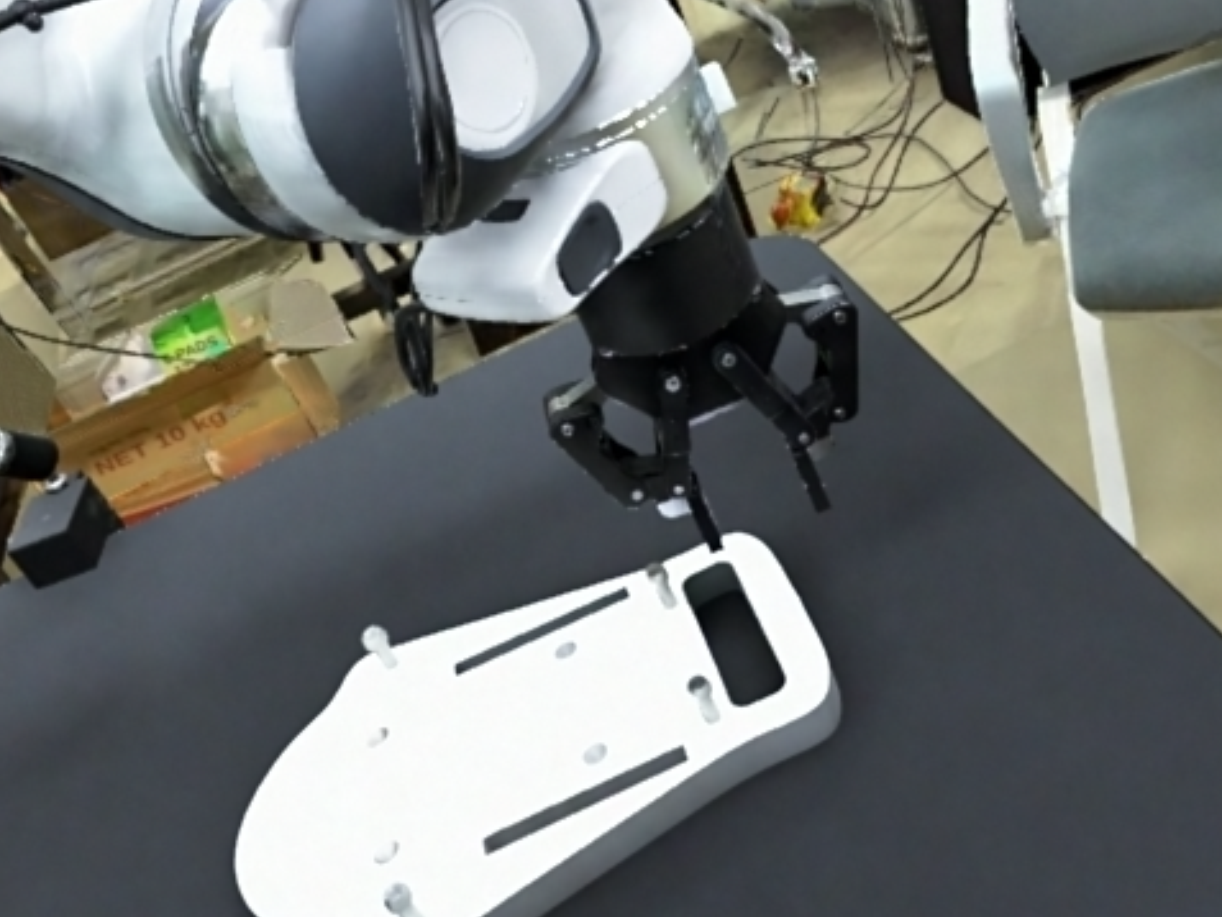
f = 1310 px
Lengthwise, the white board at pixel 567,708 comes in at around 28.0 centimetres.
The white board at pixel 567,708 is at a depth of 60.3 centimetres.
